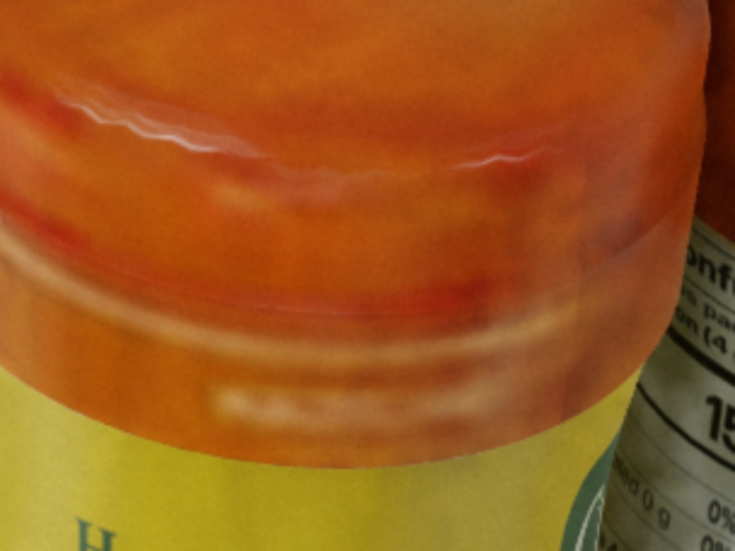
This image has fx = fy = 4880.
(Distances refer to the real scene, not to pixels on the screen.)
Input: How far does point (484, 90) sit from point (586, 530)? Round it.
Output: 7 centimeters
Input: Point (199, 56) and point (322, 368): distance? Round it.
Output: 3 centimeters
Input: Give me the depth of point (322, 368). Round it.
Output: 44 centimeters
